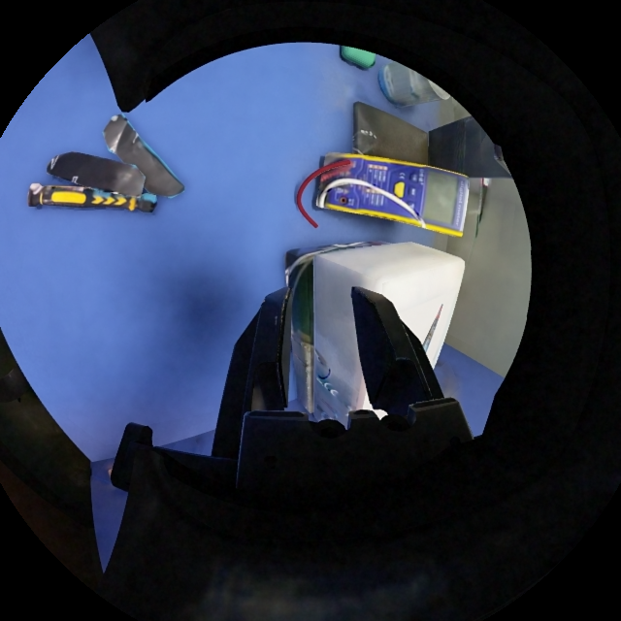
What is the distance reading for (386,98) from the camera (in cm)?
22.4

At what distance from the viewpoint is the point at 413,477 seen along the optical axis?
0.013 m

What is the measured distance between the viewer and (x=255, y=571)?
0.011 metres

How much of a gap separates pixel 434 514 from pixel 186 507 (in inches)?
0.75

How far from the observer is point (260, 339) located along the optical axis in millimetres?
67

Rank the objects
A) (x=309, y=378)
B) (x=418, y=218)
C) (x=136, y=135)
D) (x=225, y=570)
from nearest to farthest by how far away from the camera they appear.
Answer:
(x=225, y=570) → (x=136, y=135) → (x=418, y=218) → (x=309, y=378)

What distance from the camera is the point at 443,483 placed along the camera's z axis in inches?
0.48

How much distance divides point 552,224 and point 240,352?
0.074m

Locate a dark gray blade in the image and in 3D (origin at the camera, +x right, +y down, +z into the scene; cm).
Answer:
(160, 182), at (-12.0, -10.2, 15.2)

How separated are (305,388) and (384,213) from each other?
0.730 ft

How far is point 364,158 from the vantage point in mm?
202

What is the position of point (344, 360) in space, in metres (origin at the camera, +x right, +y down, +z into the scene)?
(0.030, 0.043, 0.207)

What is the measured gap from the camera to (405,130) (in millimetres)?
249

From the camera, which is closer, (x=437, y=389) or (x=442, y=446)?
(x=442, y=446)

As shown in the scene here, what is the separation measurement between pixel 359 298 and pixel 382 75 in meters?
0.315

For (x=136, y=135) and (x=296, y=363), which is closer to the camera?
(x=136, y=135)

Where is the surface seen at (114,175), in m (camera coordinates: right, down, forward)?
(-0.148, -0.103, 0.123)

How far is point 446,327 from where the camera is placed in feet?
0.827
